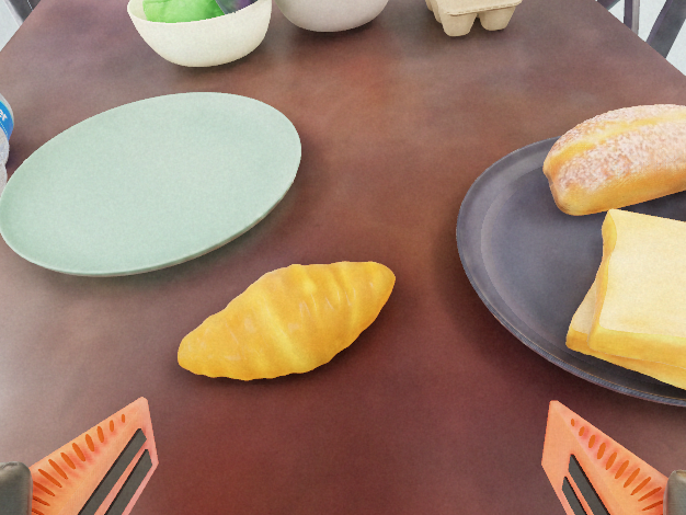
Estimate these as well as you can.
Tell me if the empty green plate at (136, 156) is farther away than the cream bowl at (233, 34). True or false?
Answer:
false
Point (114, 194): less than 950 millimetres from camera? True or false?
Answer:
true
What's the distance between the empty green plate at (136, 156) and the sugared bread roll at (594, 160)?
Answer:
413 millimetres
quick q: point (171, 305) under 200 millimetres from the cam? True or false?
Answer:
false
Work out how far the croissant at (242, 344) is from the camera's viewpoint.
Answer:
323 millimetres
